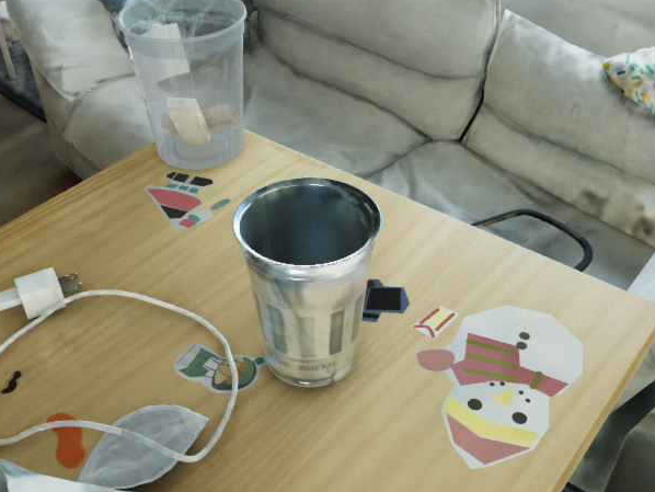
farther of the clear plastic container at x=187, y=86 and the white power adapter at x=34, y=301:
clear plastic container
farther of the white charging cable at x=2, y=301 and the surface at x=149, y=168:
surface at x=149, y=168
farther of the surface at x=428, y=262 and the surface at x=147, y=168:
surface at x=147, y=168
farther of the silver metal cup at x=314, y=225 and the surface at x=59, y=41:
surface at x=59, y=41
the surface at x=429, y=304 depth from viewpoint (centimetres):
58
farther from lens, the surface at x=404, y=260 or the surface at x=298, y=158:
surface at x=298, y=158
est. distance the clear plastic container at x=187, y=86 to the surface at x=429, y=304 (centimetres):
29
distance from the white charging cable at x=2, y=301 to the white power adapter at x=34, y=301 (centimetres):
2
